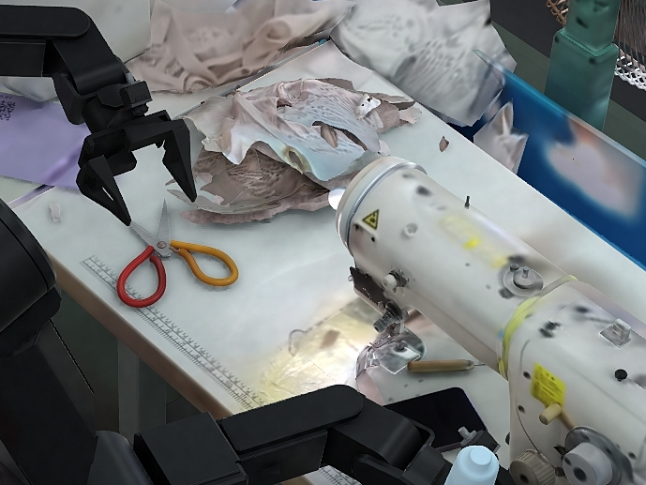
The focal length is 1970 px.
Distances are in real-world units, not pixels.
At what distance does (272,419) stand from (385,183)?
29.3 centimetres

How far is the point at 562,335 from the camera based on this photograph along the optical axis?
6.388 ft

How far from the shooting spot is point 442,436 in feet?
7.007

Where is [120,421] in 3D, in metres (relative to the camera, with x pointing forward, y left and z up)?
(2.980, 0.306, -0.270)

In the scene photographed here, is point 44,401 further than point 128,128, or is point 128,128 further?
point 128,128

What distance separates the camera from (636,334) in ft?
6.403

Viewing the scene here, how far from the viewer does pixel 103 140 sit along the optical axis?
218.3cm

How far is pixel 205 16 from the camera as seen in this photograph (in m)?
2.638

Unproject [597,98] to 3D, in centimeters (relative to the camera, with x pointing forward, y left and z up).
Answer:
(260.6, -36.3, 19.1)

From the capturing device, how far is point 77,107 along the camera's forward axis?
2208mm

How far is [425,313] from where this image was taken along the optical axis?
6.796 feet

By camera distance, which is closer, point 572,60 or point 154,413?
point 572,60

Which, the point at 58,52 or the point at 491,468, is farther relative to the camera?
the point at 58,52

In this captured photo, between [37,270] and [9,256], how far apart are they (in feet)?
0.095

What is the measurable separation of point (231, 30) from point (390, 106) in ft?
0.901

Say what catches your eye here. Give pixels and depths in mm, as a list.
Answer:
- wooden handled awl (463,366): 2212 mm
- standing fan (572,56): 2582 mm
- crumpled pinkish fabric (292,132): 2393 mm

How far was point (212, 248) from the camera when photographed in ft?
7.646

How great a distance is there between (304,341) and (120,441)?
0.375 m
